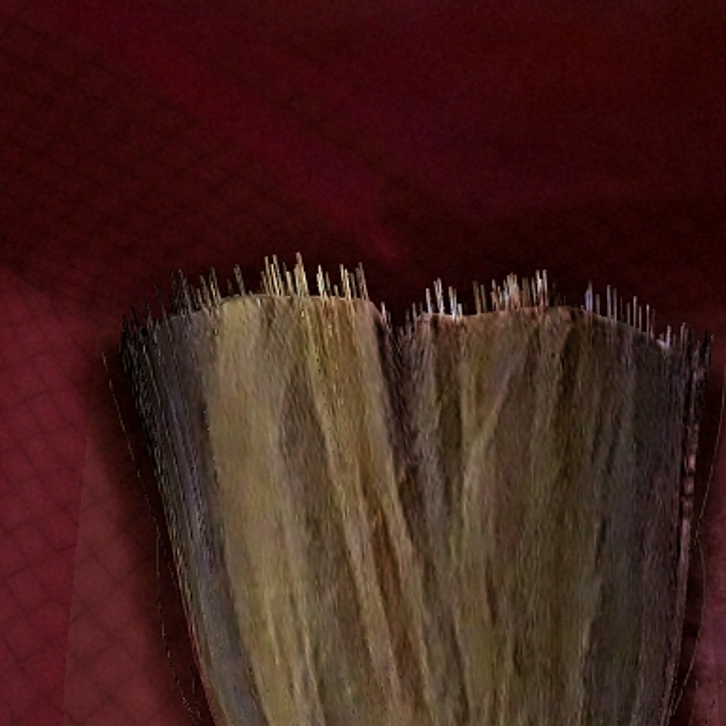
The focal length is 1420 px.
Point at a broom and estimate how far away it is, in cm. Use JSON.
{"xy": [485, 540], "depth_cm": 34.9}
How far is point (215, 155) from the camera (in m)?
0.36
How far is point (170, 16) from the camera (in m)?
0.31
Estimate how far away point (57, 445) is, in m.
0.39
